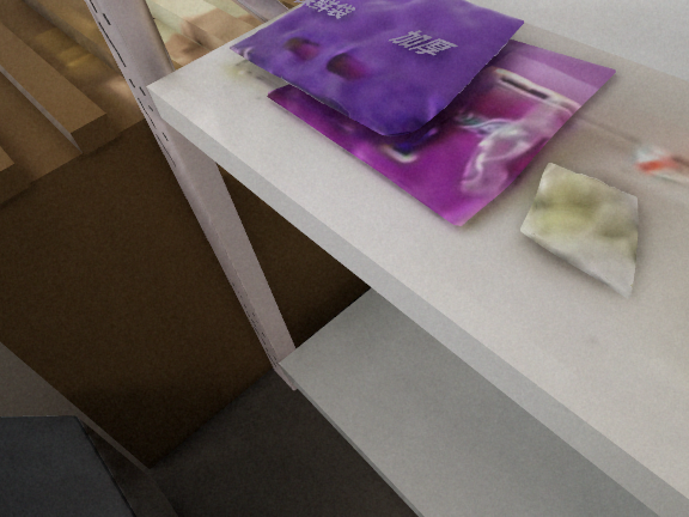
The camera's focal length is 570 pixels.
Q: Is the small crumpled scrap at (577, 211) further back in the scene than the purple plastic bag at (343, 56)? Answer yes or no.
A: No.
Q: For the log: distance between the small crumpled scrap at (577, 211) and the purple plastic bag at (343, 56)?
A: 184 mm.
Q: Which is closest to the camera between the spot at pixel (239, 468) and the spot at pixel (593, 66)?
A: The spot at pixel (593, 66).
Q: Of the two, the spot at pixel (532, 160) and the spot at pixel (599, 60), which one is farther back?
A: The spot at pixel (599, 60).
